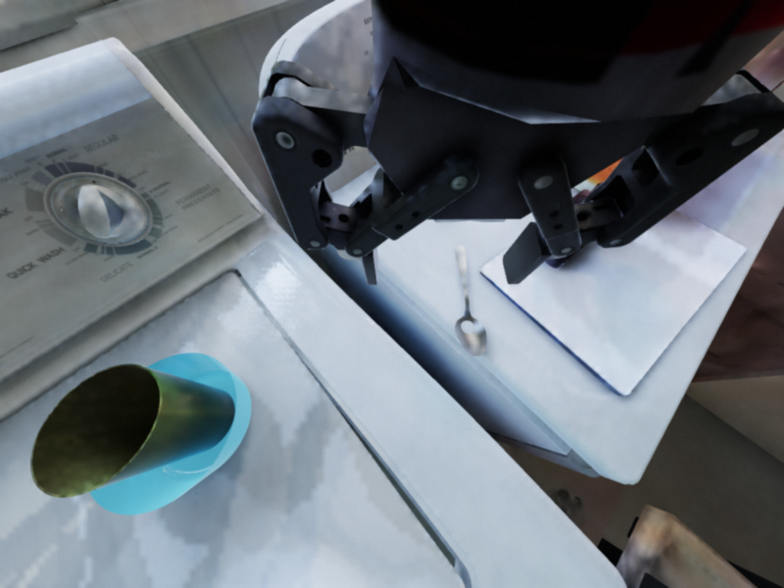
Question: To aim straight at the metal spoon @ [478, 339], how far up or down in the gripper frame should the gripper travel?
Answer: down 1.9 centimeters

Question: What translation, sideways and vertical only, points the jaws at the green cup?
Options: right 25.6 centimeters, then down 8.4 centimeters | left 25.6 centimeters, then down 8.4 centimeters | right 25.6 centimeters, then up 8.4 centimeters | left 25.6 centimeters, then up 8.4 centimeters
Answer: left 25.6 centimeters, then down 8.4 centimeters

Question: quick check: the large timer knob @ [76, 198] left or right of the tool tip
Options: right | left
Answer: left

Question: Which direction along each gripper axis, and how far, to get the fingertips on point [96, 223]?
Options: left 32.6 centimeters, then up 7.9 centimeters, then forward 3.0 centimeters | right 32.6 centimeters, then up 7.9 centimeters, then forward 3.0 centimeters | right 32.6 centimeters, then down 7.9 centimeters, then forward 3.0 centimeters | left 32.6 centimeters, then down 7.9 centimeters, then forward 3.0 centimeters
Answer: left 32.6 centimeters, then up 7.9 centimeters, then forward 3.0 centimeters

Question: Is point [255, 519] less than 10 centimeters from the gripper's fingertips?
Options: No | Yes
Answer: No

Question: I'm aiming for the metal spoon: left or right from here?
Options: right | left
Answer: right

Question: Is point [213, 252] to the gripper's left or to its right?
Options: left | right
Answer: left

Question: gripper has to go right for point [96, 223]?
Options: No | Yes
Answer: No

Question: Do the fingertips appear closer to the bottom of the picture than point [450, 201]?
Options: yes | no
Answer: yes

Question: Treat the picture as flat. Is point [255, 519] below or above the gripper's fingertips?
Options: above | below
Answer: below

